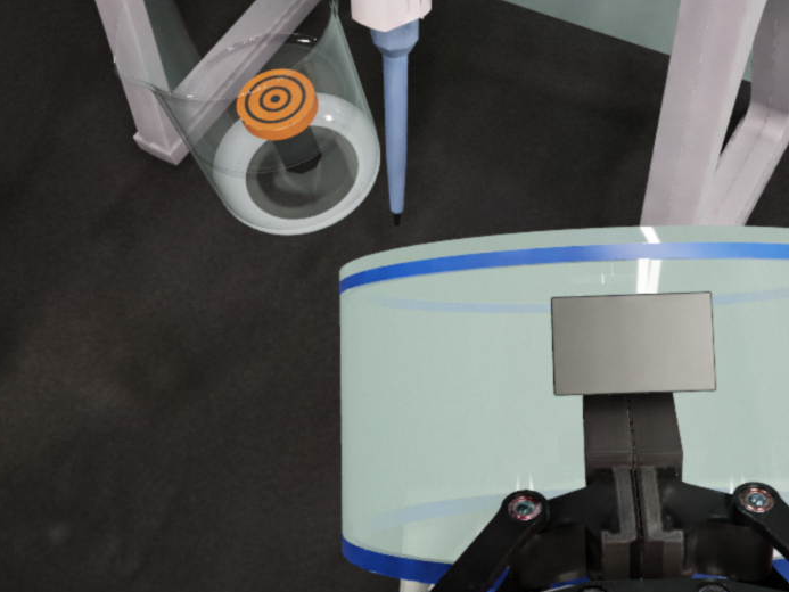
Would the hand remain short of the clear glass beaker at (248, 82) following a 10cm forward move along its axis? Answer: yep
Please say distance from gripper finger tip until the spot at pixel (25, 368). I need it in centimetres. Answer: 38.5
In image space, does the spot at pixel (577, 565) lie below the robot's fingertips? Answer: yep
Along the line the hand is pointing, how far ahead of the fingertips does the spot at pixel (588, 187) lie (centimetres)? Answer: 30.4
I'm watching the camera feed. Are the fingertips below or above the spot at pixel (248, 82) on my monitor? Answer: below
